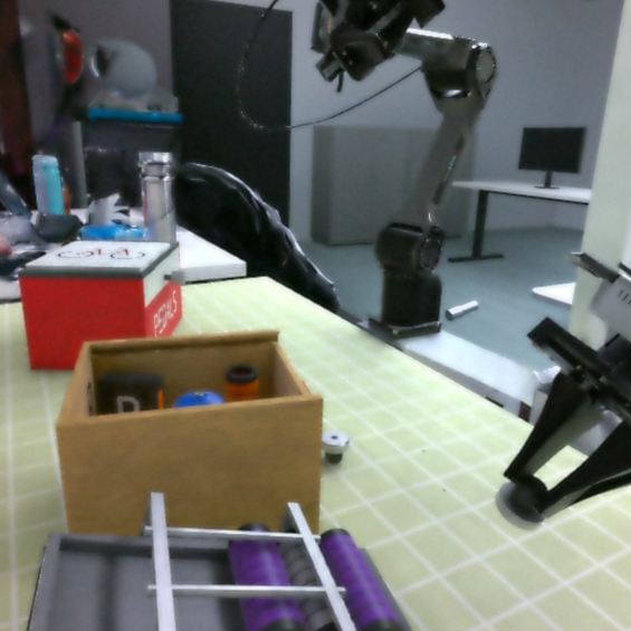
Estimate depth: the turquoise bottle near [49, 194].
about 62 inches

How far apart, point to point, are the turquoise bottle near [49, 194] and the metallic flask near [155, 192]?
about 17 inches

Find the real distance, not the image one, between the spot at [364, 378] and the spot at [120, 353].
about 13 inches

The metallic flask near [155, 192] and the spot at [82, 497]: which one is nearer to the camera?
the spot at [82, 497]

